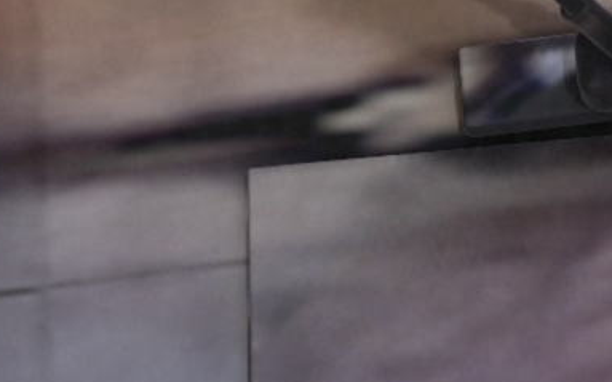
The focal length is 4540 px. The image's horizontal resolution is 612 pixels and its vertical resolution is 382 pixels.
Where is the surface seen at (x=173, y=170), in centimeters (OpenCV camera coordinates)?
(-8.8, -1.4, 301.4)

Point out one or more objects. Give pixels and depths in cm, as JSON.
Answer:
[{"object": "black stand", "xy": [577, 82], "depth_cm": 293.2}]

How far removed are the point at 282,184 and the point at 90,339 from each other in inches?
6.38

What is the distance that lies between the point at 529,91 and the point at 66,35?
326 millimetres

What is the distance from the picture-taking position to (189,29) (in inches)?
120.18

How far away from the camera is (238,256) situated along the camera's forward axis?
9.779 ft

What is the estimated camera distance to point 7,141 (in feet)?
9.988

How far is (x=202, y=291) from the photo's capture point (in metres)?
2.976

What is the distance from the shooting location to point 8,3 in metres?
3.085

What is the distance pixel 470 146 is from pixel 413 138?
0.039 metres

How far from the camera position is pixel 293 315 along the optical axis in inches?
116.01

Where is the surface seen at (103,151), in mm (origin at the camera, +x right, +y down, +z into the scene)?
(-135, -27, 3029)

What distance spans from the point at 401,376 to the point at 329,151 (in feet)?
0.568

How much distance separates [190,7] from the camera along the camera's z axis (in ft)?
10.036

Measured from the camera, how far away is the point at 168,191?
300.9cm
